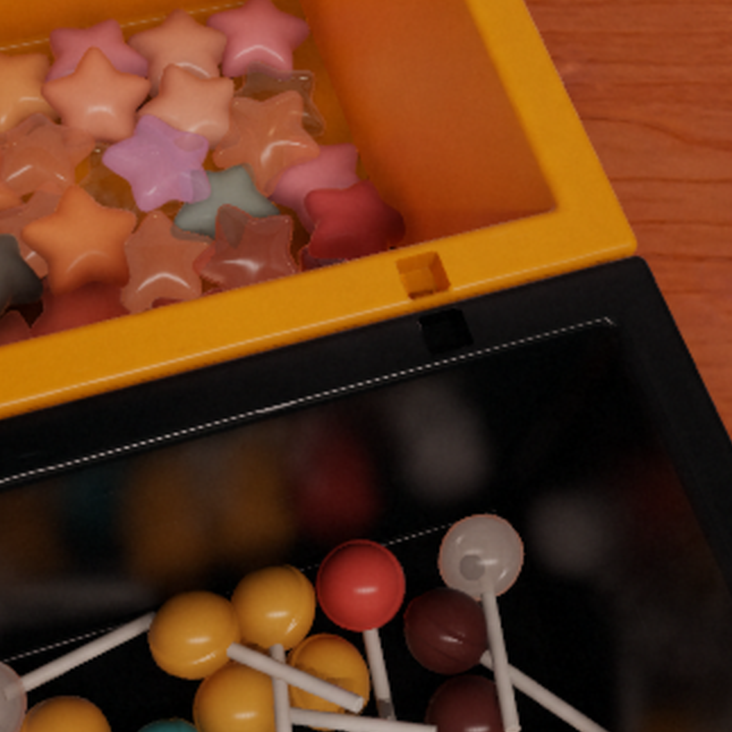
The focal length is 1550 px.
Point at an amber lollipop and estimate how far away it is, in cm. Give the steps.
Pixel: (259, 594)
Edge pixels: (235, 589), (310, 626)
Apparent size = sqrt((310 - 235)^2 + (626 - 589)^2) = 84 px
Actual size ≈ 1.4 cm
Depth = focal length * actual size / apparent size = 1550 * 1.4 / 84 = 25.8 cm
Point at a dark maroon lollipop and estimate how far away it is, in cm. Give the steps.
Pixel: (452, 649)
Edge pixels: (442, 587), (452, 674)
Apparent size = sqrt((452 - 442)^2 + (674 - 587)^2) = 88 px
Actual size ≈ 1.4 cm
Depth = focal length * actual size / apparent size = 1550 * 1.4 / 88 = 24.7 cm
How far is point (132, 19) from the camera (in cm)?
33.0
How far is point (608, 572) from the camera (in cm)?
24.6
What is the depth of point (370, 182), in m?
0.309
